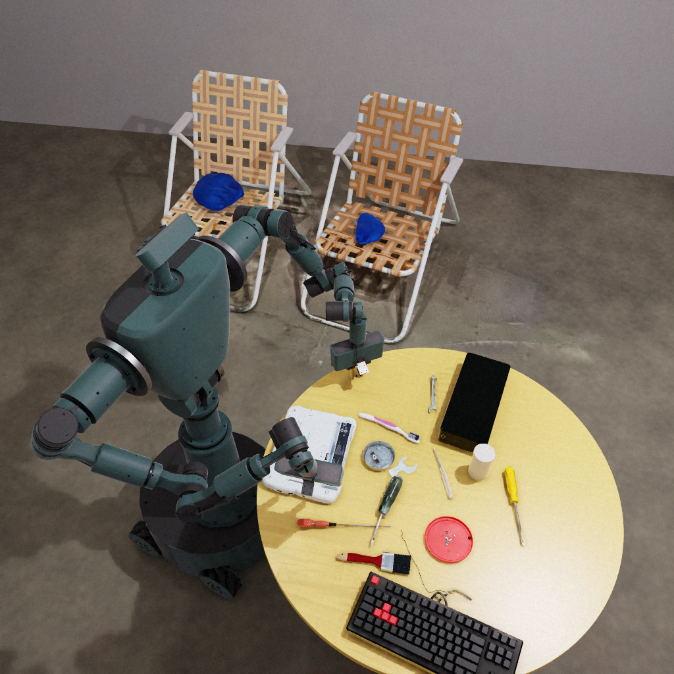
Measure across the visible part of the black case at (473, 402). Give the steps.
Real size ~ 13.2 cm
Edge pixels: (451, 396), (497, 410)
Apparent size = sqrt((497 - 451)**2 + (410 - 396)**2) = 48 px
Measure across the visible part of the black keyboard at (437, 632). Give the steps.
Real size ~ 14.6 cm
Edge pixels: (421, 668), (449, 607)
Apparent size = sqrt((449 - 421)**2 + (668 - 607)**2) = 67 px
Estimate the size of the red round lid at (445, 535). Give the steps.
Real size ~ 12.1 cm
Edge pixels: (431, 521), (466, 557)
Apparent size = sqrt((466 - 431)**2 + (557 - 521)**2) = 50 px
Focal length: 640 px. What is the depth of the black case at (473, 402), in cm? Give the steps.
Depth = focal length * real size / apparent size = 640 * 13.2 / 48 = 176.0 cm
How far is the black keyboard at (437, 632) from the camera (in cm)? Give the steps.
Depth = focal length * real size / apparent size = 640 * 14.6 / 67 = 139.5 cm
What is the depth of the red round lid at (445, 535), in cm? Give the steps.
Depth = focal length * real size / apparent size = 640 * 12.1 / 50 = 154.9 cm
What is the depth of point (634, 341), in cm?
303.5
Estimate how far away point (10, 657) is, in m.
2.14
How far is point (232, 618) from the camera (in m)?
2.22
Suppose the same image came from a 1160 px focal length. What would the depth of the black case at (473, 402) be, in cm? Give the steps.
Depth = focal length * real size / apparent size = 1160 * 13.2 / 48 = 319.0 cm
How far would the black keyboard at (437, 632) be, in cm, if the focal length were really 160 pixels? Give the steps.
Depth = focal length * real size / apparent size = 160 * 14.6 / 67 = 34.9 cm
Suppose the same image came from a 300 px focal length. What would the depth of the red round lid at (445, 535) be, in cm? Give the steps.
Depth = focal length * real size / apparent size = 300 * 12.1 / 50 = 72.6 cm
